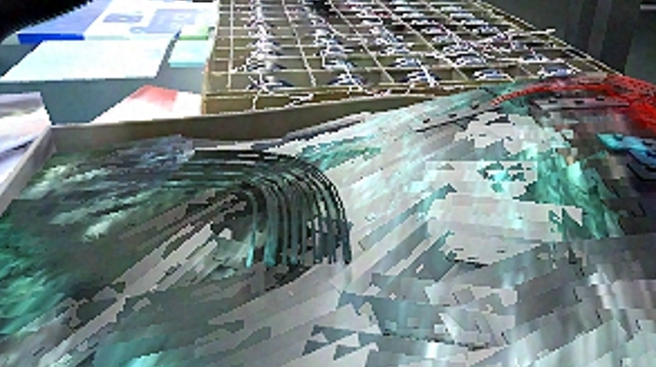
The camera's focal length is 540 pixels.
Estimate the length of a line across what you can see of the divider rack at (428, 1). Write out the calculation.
True span ≈ 41.0 cm
Edges: (208, 53), (557, 38)
Span in pixels = √((557 − 208)² + (53 − 38)²) = 349 px
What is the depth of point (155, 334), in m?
0.200
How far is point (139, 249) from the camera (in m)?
0.251
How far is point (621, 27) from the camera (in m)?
1.172
